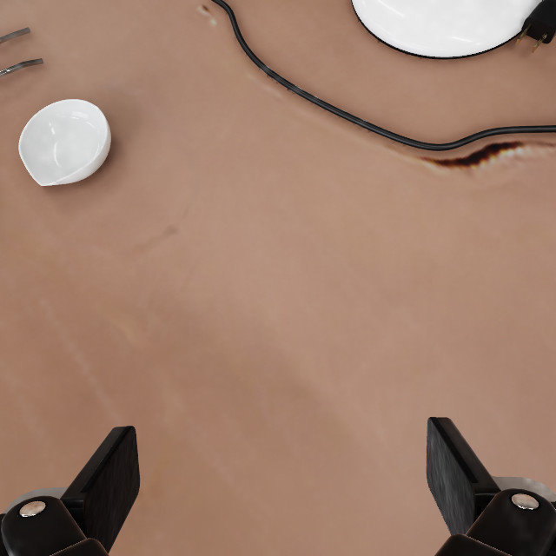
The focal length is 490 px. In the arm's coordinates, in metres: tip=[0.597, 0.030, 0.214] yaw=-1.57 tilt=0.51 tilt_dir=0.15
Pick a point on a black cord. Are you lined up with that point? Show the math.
Black cord: pixel (528, 129)
Going straight down, the gripper lands at: (308, 438)
Gap right in the image ~ 0.158 m
Gap up in the image ~ 0.197 m
Image right, in the arm's axes = (cos(yaw), sin(yaw)) = (cos(-1.57), sin(-1.57)) = (0.001, -1.000)
Image up, in the arm's axes = (-sin(yaw), cos(yaw)) = (1.000, 0.001)
Move = gap right * image right + gap up * image up = 0.158 * (0.001, -1.000) + 0.197 * (1.000, 0.001) = (0.197, -0.158) m
Goal = tip + move = (0.597, 0.030) + (0.197, -0.158) = (0.794, -0.128) m
Length of the move = sqrt(0.197**2 + (-0.158)**2) = 0.253 m
Lined up (within 0.02 m)? 0.253 >= 0.02, so no
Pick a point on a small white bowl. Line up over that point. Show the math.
Small white bowl: pixel (74, 137)
Going straight down, the gripper lands at: (308, 438)
Gap right in the image ~ -0.172 m
Gap up in the image ~ 0.225 m
Image right, in the arm's axes = (cos(yaw), sin(yaw)) = (cos(-1.57), sin(-1.57)) = (0.001, -1.000)
Image up, in the arm's axes = (-sin(yaw), cos(yaw)) = (1.000, 0.001)
Move = gap right * image right + gap up * image up = -0.172 * (0.001, -1.000) + 0.225 * (1.000, 0.001) = (0.225, 0.172) m
Goal = tip + move = (0.597, 0.030) + (0.225, 0.172) = (0.822, 0.202) m
Length of the move = sqrt(0.225**2 + 0.172**2) = 0.283 m
Lined up to begin with (within 0.02 m)? 0.283 >= 0.02, so no
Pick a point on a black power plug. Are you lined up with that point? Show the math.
Black power plug: pixel (541, 25)
Going straight down, the gripper lands at: (308, 438)
Gap right in the image ~ 0.177 m
Gap up in the image ~ 0.275 m
Image right, in the arm's axes = (cos(yaw), sin(yaw)) = (cos(-1.57), sin(-1.57)) = (0.001, -1.000)
Image up, in the arm's axes = (-sin(yaw), cos(yaw)) = (1.000, 0.001)
Move = gap right * image right + gap up * image up = 0.177 * (0.001, -1.000) + 0.275 * (1.000, 0.001) = (0.275, -0.177) m
Goal = tip + move = (0.597, 0.030) + (0.275, -0.177) = (0.872, -0.147) m
Length of the move = sqrt(0.275**2 + (-0.177)**2) = 0.327 m
Lined up (within 0.02 m)? 0.327 >= 0.02, so no
